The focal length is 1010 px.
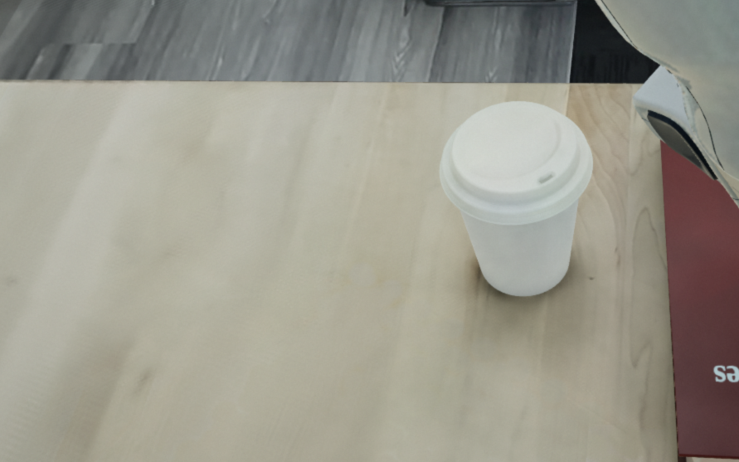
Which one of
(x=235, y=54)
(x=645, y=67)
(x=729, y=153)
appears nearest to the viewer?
(x=729, y=153)

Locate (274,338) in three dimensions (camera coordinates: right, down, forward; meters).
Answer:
(-0.058, 0.065, 0.613)

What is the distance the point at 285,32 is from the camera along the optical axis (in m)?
2.173

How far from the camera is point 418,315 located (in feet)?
1.985

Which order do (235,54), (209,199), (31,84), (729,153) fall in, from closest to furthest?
(729,153), (209,199), (31,84), (235,54)

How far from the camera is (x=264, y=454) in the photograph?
0.565 meters

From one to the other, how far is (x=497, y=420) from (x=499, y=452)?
19 millimetres

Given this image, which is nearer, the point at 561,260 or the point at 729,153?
the point at 729,153

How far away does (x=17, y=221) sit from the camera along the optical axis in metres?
0.714

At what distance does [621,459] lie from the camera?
1.729 feet

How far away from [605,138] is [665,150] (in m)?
0.070

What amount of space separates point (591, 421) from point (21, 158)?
46.1 cm

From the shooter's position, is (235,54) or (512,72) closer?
(512,72)

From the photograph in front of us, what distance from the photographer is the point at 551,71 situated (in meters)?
1.959

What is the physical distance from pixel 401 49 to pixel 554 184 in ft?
5.231

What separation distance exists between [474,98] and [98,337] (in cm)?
30.2

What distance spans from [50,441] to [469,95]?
35.9cm

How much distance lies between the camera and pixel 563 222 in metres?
0.548

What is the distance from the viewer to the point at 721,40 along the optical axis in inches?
7.44

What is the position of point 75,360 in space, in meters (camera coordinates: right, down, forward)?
(-0.182, 0.080, 0.628)

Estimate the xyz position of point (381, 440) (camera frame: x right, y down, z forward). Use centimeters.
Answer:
(0.7, 11.5, 55.8)

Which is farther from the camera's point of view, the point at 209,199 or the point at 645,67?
the point at 645,67

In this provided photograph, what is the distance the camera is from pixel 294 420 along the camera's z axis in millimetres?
575
